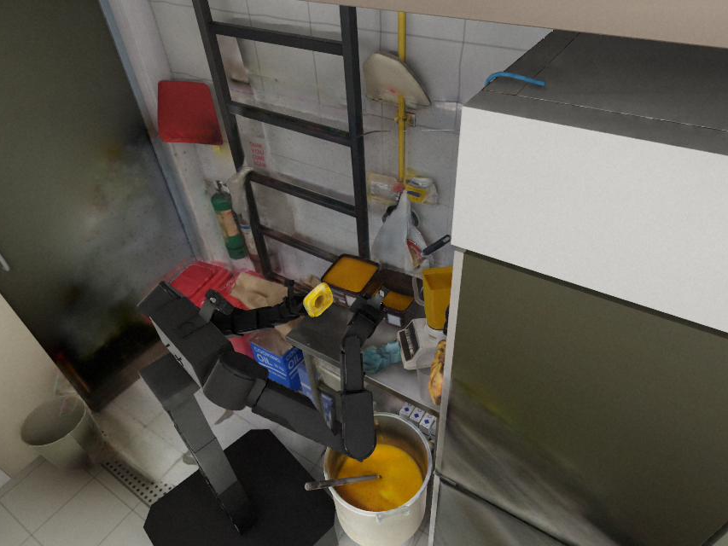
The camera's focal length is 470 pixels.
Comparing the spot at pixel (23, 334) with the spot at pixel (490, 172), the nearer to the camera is the spot at pixel (490, 172).
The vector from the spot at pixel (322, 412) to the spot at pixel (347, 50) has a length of 152 cm.
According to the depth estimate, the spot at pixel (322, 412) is 216 cm from the camera.
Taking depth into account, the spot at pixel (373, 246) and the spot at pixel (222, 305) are 86 cm apart.
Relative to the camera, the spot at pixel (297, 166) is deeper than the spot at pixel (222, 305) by 88 cm.
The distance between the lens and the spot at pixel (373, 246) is 202 cm.
